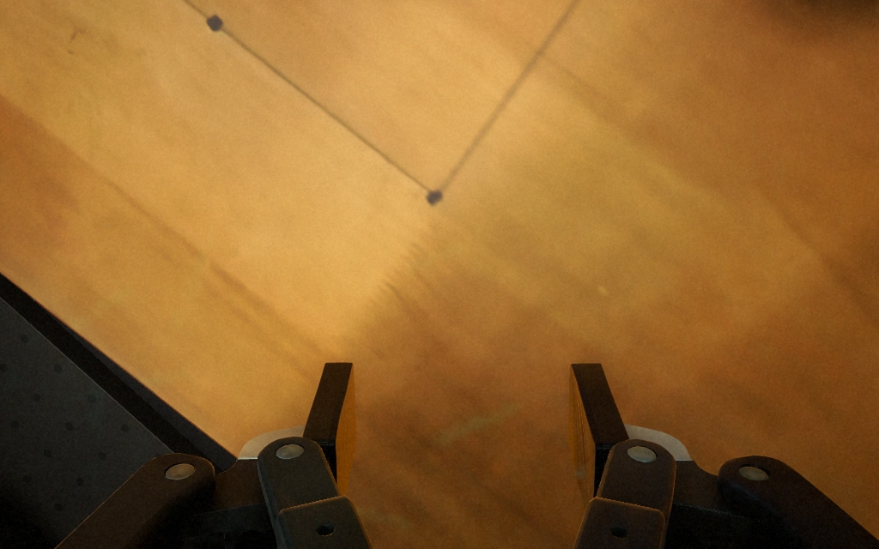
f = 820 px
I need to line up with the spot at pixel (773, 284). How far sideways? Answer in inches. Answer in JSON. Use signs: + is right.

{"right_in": 4.4}

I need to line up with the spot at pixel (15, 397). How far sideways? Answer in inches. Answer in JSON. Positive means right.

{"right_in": -10.0}

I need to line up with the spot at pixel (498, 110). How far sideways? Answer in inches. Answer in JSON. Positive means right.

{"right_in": 0.6}

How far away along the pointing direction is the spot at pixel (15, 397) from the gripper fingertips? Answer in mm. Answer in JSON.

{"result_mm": 250}

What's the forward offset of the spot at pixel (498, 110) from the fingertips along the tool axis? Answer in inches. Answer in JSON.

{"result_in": 4.4}

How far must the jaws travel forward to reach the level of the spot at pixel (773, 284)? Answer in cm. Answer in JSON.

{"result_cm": 9.0}

